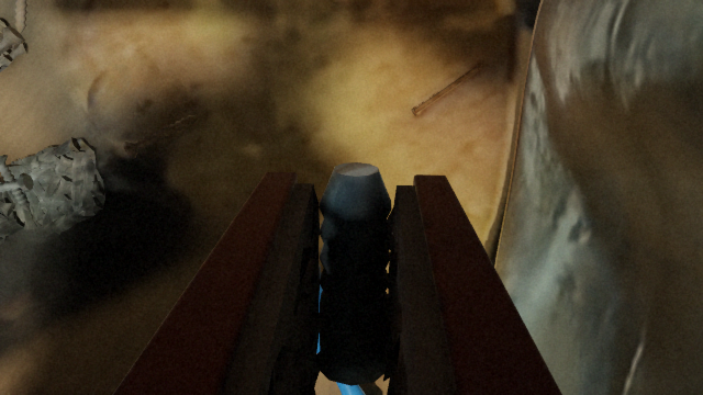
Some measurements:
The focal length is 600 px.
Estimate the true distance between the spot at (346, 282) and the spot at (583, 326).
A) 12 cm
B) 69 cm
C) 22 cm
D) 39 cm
A

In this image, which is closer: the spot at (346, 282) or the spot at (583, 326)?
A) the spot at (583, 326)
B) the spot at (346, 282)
B

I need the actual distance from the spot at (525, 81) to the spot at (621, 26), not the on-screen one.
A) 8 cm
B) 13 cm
A

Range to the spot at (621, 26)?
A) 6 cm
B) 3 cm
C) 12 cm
C

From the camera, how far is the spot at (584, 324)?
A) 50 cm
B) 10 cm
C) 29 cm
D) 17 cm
D

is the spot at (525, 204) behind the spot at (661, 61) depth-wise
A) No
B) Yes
B

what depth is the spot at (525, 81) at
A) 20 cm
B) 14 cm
A

